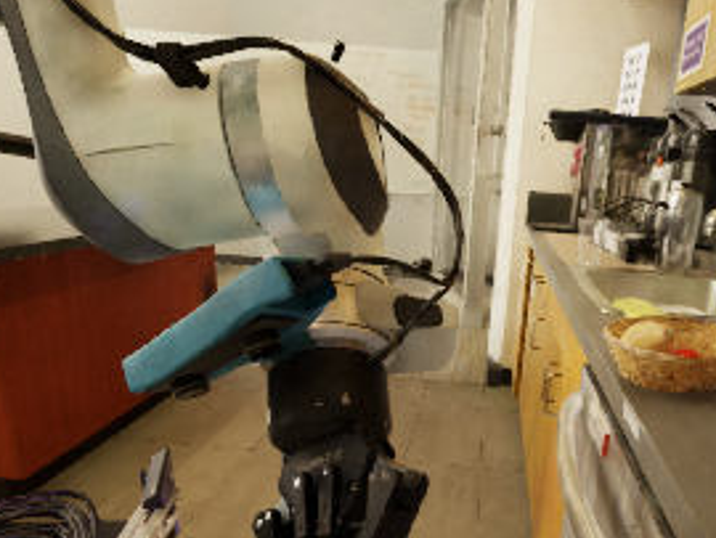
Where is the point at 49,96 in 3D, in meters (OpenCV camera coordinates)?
(-0.147, -0.080, 0.361)

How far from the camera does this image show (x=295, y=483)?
0.351 metres

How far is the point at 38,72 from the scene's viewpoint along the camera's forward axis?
0.359 m

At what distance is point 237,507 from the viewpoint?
1.964m

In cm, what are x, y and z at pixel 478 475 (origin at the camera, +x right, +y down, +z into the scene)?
(46.5, 78.4, 212.7)

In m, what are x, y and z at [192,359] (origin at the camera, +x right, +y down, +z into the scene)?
(-0.081, 0.051, 0.335)

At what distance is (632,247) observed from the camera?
167.5 cm

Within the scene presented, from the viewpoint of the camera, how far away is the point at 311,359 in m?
0.361

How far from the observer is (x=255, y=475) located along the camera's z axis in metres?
2.172

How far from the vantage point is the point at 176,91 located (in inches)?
14.02

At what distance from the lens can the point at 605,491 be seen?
0.643 meters

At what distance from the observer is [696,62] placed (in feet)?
4.796
